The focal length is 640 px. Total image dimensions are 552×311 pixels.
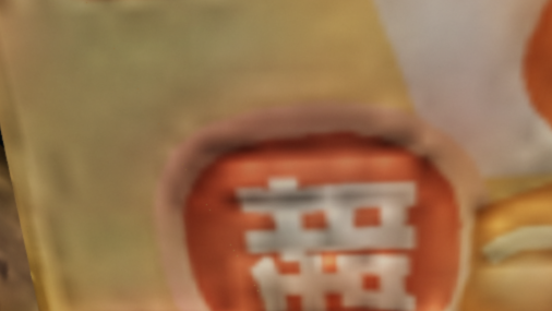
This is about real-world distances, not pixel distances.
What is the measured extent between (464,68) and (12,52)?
3.7 cm

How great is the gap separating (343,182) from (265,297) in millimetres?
14

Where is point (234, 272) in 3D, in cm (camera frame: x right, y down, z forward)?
(-0.4, 1.1, 6.1)

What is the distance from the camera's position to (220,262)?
60 millimetres

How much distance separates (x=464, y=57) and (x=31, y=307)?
0.076 m

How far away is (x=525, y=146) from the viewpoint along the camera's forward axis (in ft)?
0.179

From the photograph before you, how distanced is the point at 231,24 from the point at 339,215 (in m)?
0.020

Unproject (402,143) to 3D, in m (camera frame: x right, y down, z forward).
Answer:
(0.011, -0.001, 0.055)

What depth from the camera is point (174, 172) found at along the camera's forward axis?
0.056m

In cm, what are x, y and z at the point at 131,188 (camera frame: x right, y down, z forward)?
(-1.3, 0.3, 5.7)

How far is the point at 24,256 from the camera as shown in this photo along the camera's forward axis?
103 mm

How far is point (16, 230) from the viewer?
0.345 ft

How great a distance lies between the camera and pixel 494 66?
5.2 centimetres

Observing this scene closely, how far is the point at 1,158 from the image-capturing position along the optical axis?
0.114 metres

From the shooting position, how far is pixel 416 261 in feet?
0.196

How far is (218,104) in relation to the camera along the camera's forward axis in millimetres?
54
